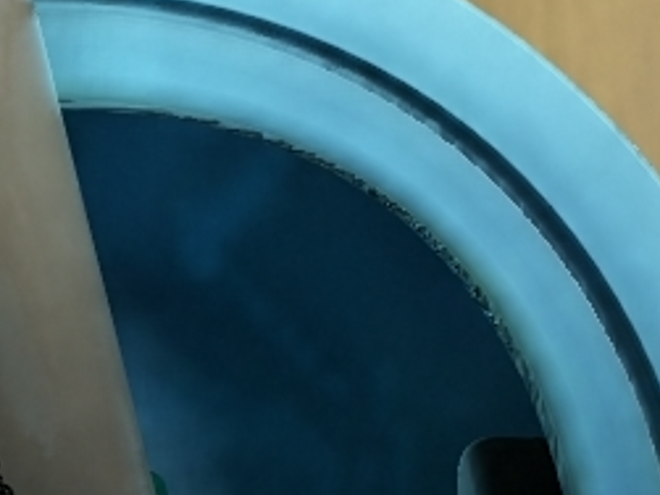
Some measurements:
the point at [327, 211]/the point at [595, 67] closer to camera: The point at [327, 211].
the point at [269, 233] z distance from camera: 0.206 m.
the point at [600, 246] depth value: 0.141 m.
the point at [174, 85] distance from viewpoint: 0.144 m.
